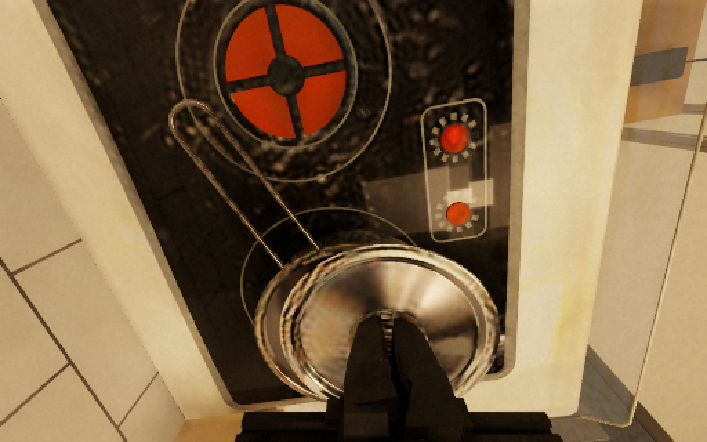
Does the silver pot located at (294,267) sit beyond the 5cm mark from the camera? Write 1 for yes and 0 for no.
Answer: 1
What distance separates the spot at pixel (341,185) from the camera (centimetres)?
Answer: 14.5
which is deeper the spot at pixel (475,159) or the spot at pixel (700,362)
Answer: spot at pixel (700,362)
Estimate depth: the spot at pixel (457,351). Measure in centimetres.
Answer: 13.8
How far back from the lens is the spot at pixel (508,232) (centimetres)?
Answer: 15.4
